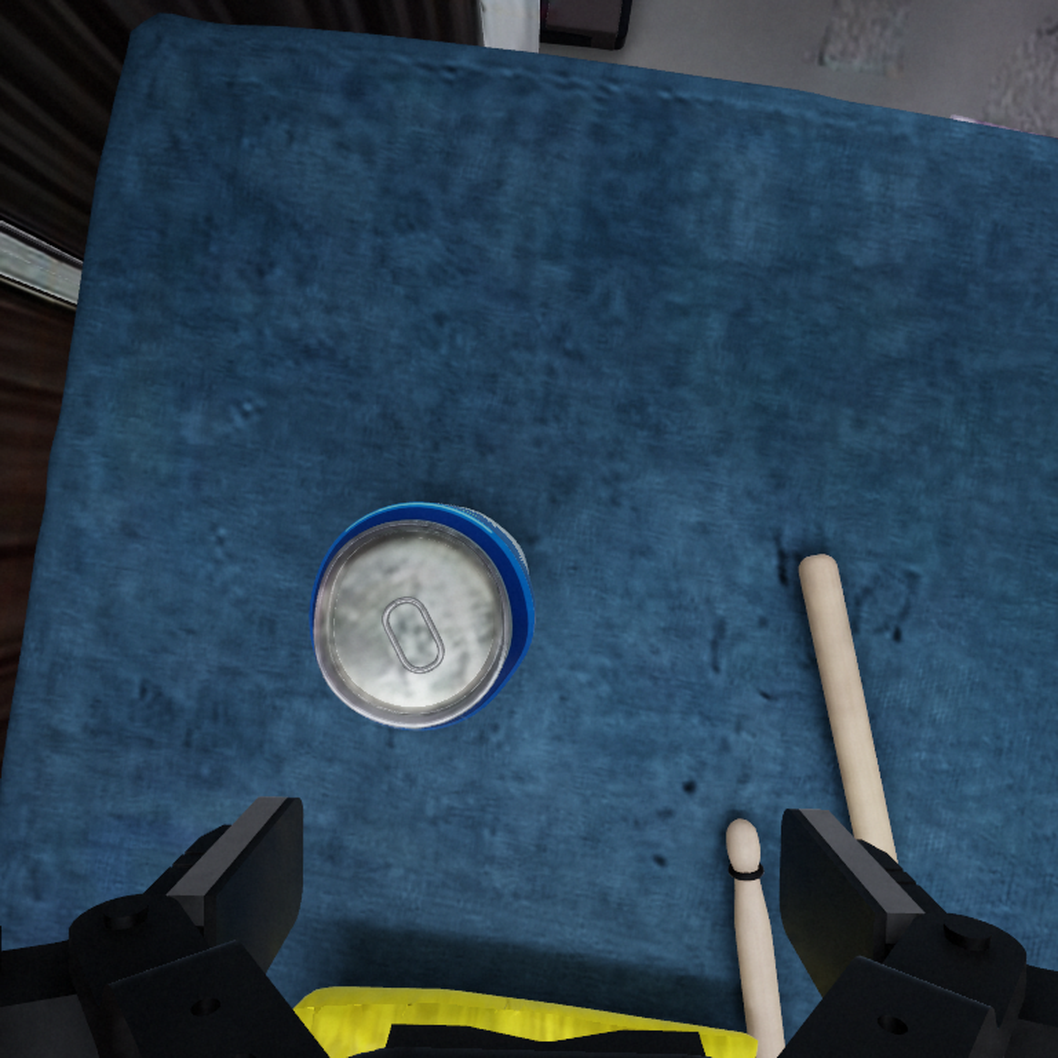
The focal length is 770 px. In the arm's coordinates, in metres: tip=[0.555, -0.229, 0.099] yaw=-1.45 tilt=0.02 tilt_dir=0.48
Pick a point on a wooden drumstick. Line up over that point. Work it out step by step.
Wooden drumstick: pixel (850, 718)
Where the gripper would land: (541, 658)
Error right in the picture ≈ 0.123 m
Error up in the picture ≈ -0.019 m
Picture right, in the arm's axes = (cos(yaw), sin(yaw)) = (cos(-1.45), sin(-1.45)) = (0.121, -0.993)
Picture up, in the arm's axes = (-sin(yaw), cos(yaw)) = (0.993, 0.121)
Move = error right × picture right + error up × picture up = 0.123 × (0.121, -0.993) + (-0.019) × (0.993, 0.121) = (-0.004, -0.124) m
New position = tip + move = (0.555, -0.229) + (-0.004, -0.124) = (0.551, -0.353) m
Distance to move = √((-0.004)² + (-0.124)²) = 0.124 m
Lined up before the move (within 0.02 m)? 0.124 ≥ 0.02, so no
